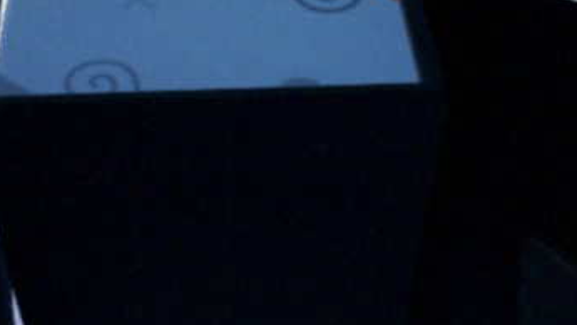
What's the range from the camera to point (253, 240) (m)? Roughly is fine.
Point (253, 240) sits about 0.15 meters away.
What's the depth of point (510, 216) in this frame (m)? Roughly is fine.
It's roughly 0.18 meters from the lens.
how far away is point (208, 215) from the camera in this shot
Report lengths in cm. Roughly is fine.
Its depth is about 15 centimeters.
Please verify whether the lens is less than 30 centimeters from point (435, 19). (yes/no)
yes
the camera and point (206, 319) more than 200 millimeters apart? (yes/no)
no
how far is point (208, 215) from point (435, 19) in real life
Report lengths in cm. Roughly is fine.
Close to 5 centimeters.
